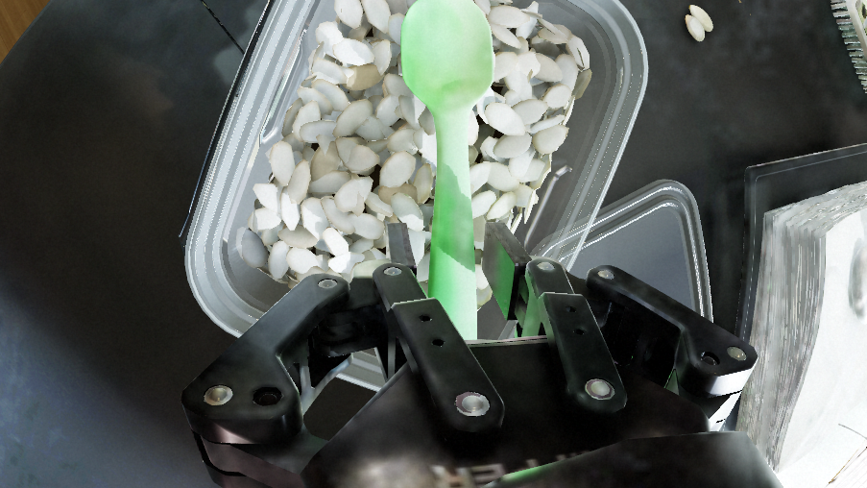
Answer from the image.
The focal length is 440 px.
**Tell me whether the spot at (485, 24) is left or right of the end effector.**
right

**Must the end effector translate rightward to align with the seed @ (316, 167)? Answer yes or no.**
no

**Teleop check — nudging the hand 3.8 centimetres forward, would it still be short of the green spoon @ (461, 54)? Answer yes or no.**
no

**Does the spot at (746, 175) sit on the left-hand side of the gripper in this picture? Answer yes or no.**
no

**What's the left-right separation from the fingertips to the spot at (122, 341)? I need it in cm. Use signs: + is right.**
-18.4

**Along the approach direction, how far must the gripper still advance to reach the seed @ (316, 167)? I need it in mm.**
15

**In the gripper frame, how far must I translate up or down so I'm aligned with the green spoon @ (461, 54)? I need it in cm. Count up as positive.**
7.3

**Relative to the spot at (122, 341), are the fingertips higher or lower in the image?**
higher

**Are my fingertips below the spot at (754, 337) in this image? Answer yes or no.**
no

